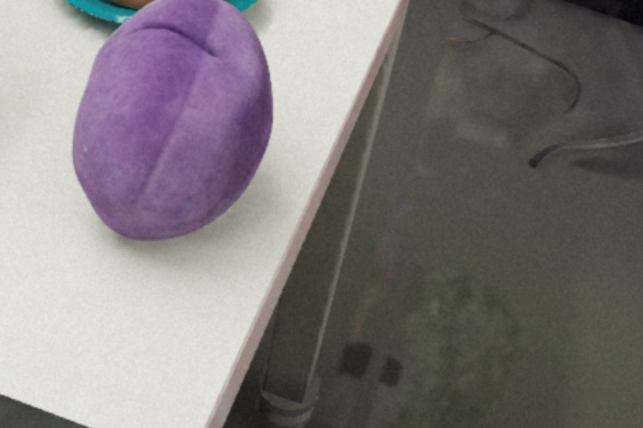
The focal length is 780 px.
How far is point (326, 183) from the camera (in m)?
0.336
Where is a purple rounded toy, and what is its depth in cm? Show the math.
Position in the image: (181, 54)
Edge pixels: (85, 88), (265, 149)
Size in pixels = √((265 − 85)² + (149 − 88)²) = 190 px
Physical size ≈ 5.9 cm
Depth = focal length × physical size / size in pixels = 780 × 5.9 / 190 = 24.2 cm
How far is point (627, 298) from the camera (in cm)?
139.4
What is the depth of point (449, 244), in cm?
141.4
